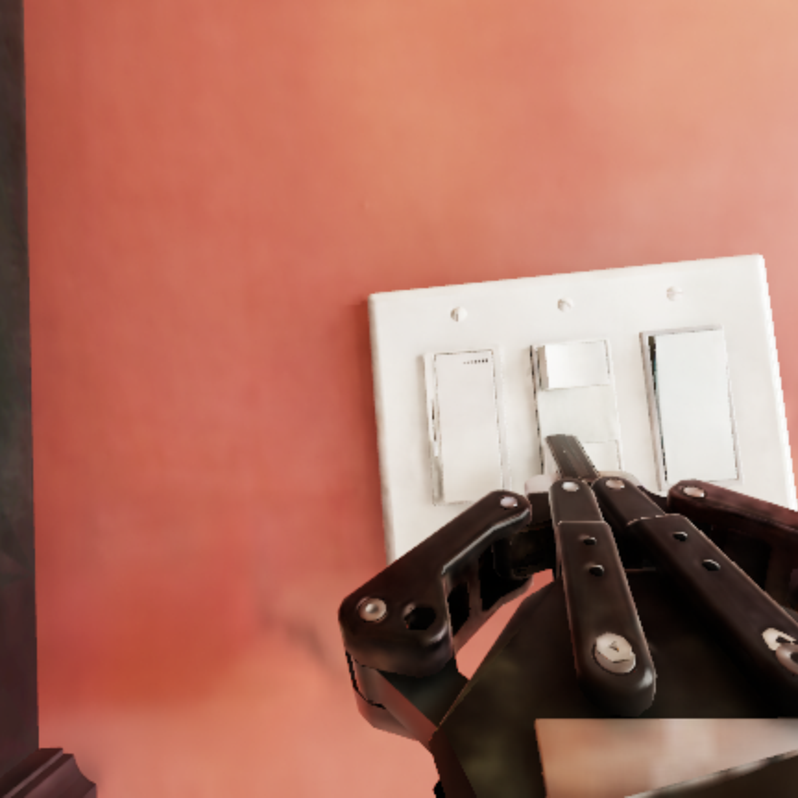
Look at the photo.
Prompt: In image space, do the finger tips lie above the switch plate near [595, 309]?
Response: No.

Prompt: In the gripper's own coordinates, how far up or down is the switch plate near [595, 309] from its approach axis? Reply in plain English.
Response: The TCP, moving up or down in the gripper frame to center on the switch plate near [595, 309], needs to go 5.2 centimetres up.

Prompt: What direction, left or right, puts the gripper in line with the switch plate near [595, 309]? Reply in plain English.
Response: To reach the switch plate near [595, 309], the hand has to go right.

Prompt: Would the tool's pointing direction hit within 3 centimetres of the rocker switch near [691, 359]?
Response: no

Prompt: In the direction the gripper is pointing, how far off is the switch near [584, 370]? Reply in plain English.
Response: Measured along the approach axis, the fingertips are short of the switch near [584, 370] by 2.4 centimetres.

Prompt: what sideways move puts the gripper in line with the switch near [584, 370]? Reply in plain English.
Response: Relative to the jaws, the side-to-side position of the switch near [584, 370] is 1.3 centimetres right.

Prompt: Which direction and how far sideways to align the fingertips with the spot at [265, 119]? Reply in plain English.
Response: Measured left/right from the fingertips, the spot at [265, 119] sits 13.3 centimetres left.

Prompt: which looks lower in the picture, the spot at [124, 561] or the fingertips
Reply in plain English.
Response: The spot at [124, 561] is lower in the picture.

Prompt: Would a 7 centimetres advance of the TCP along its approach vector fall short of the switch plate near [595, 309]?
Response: no

